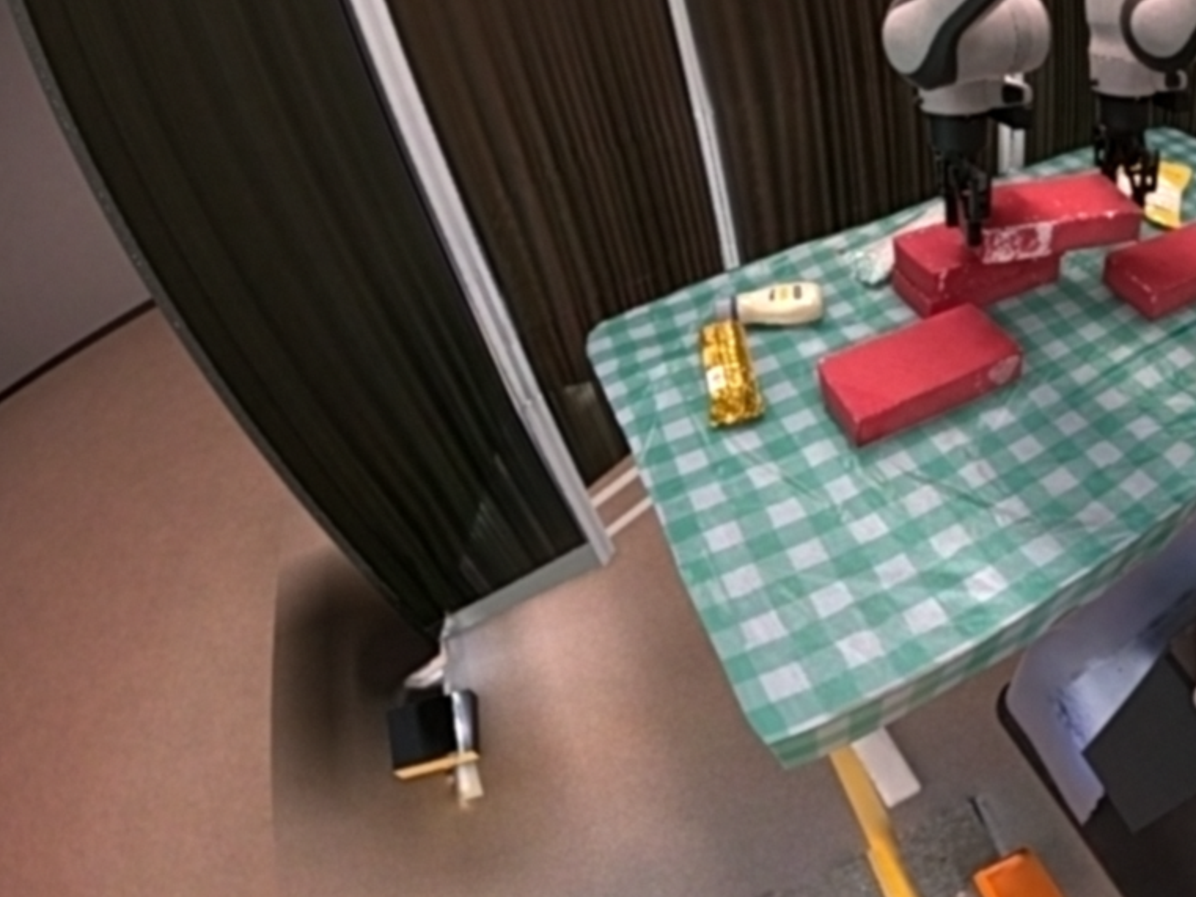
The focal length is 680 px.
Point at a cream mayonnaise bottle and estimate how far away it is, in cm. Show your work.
Position in the image: (796, 308)
Edges: (737, 303), (821, 303)
Apparent size = 821 - 737 = 84 px
Real size ≈ 12.0 cm
Distance = focal length * real size / apparent size = 680 * 12.0 / 84 = 97.1 cm
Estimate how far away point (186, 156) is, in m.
0.80
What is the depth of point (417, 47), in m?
0.91
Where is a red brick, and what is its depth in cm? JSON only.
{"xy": [1155, 286], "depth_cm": 77.4}
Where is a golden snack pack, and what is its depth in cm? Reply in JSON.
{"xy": [733, 391], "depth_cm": 82.3}
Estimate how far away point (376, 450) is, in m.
1.19
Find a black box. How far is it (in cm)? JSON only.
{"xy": [442, 743], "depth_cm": 124.0}
